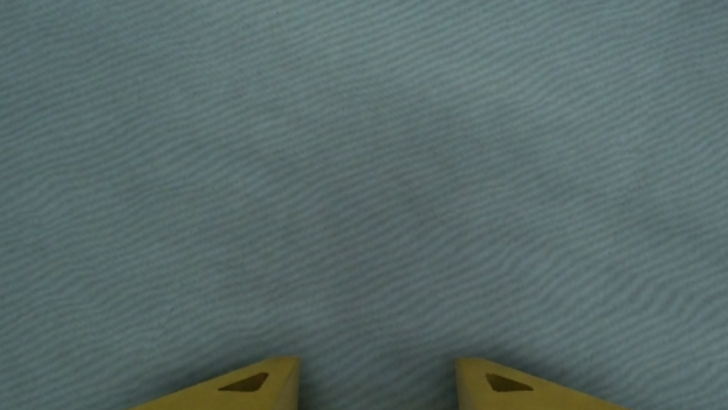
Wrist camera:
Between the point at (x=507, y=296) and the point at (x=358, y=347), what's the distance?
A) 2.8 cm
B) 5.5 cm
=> A
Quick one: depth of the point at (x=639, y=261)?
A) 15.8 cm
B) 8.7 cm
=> B
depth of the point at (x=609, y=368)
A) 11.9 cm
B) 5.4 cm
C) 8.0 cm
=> C
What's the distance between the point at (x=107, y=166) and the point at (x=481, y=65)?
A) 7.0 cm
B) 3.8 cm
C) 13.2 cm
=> A
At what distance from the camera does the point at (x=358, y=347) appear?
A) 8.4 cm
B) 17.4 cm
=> A
